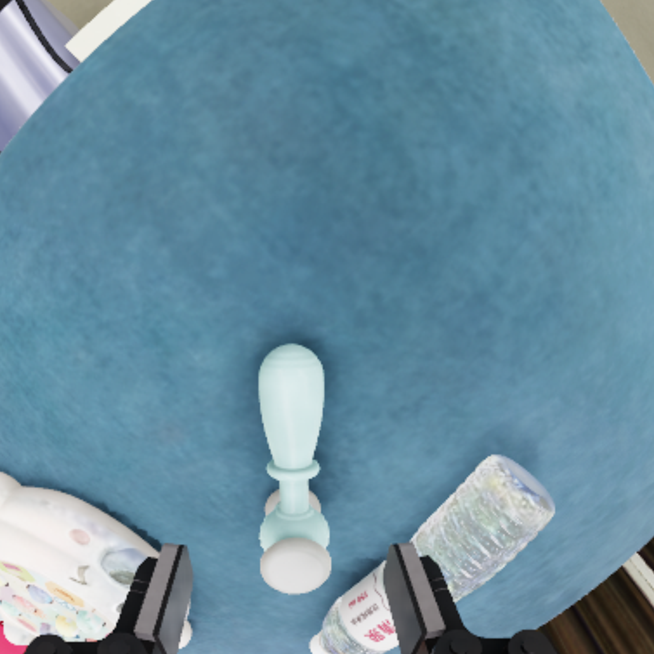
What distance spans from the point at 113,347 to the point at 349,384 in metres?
0.135

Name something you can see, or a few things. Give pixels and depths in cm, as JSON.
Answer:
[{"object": "green hammer", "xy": [299, 379], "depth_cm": 18.0}, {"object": "clear plastic water bottle", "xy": [474, 517], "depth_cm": 20.3}]

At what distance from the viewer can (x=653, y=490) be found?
0.974 feet

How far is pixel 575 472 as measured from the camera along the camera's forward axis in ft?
0.863

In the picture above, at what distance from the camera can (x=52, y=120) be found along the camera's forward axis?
0.513ft

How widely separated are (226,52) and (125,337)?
16.3 cm

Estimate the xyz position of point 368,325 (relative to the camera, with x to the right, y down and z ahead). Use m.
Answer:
(0.022, -0.001, 0.208)

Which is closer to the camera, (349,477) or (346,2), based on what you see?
(346,2)

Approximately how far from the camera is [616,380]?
0.242 meters

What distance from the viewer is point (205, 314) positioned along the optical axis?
197 mm

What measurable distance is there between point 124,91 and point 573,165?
26.3 cm

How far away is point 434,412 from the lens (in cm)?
22.8

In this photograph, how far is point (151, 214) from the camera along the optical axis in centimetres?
17.9

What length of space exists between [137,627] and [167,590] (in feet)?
0.049

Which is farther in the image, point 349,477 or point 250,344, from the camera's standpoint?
point 349,477

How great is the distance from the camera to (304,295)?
0.200 metres

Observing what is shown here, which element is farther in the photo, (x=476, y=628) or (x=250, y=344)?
(x=476, y=628)

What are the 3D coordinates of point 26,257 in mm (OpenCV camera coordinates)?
(-173, -37, 177)
